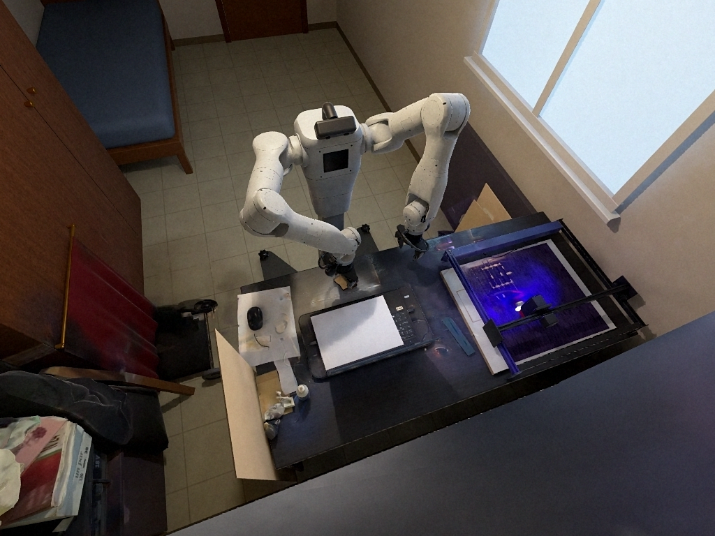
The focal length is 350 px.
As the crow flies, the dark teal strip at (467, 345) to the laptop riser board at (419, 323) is 0.19 metres.
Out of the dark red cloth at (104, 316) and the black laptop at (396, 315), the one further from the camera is the dark red cloth.
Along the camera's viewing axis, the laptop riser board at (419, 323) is 1.36 metres out.
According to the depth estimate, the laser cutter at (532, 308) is 1.31 metres from the camera.
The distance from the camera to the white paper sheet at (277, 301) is 1.40 metres.
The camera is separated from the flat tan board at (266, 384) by 1.23 metres.
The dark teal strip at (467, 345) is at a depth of 1.34 metres.
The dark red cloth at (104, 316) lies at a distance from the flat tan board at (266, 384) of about 0.90 metres.
